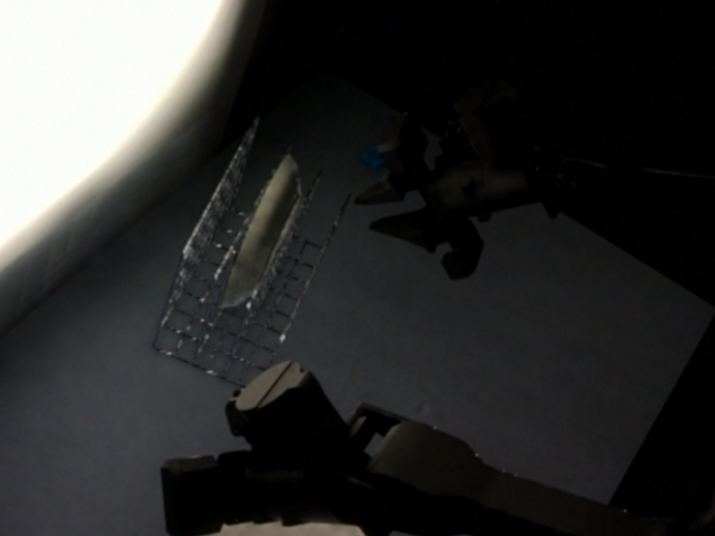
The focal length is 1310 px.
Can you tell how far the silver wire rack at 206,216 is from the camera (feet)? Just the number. 4.3
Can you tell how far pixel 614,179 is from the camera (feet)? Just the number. 4.1
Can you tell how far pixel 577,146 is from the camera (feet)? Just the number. 4.2
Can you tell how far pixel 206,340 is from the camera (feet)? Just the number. 4.6
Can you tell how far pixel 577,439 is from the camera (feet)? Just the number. 4.8
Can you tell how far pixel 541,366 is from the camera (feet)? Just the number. 5.0
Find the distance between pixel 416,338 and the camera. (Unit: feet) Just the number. 4.9
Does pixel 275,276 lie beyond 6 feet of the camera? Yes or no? No
